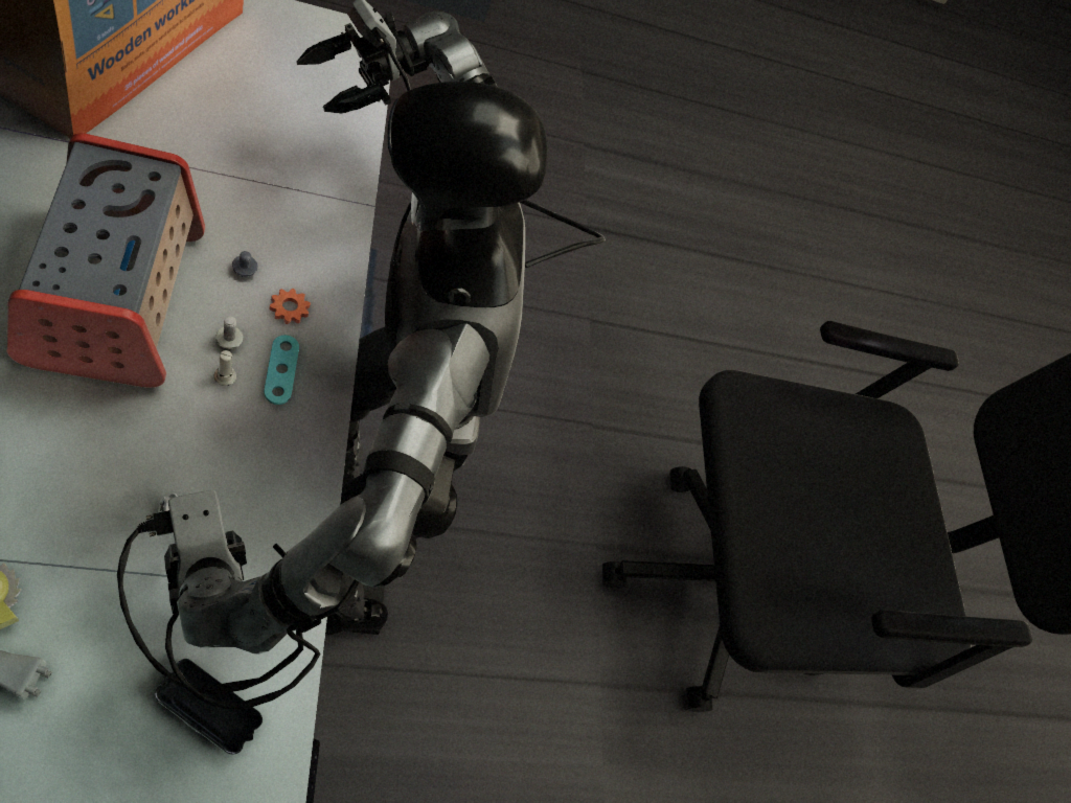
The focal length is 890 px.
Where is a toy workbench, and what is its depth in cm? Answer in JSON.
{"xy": [89, 310], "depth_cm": 97.9}
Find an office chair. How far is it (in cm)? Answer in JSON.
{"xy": [821, 597], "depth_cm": 157.2}
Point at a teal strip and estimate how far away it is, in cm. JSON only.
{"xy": [288, 381], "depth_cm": 118.6}
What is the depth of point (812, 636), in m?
1.530
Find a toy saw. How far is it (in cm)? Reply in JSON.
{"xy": [18, 683], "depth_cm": 91.0}
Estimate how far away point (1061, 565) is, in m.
1.526
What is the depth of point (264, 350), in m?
1.202
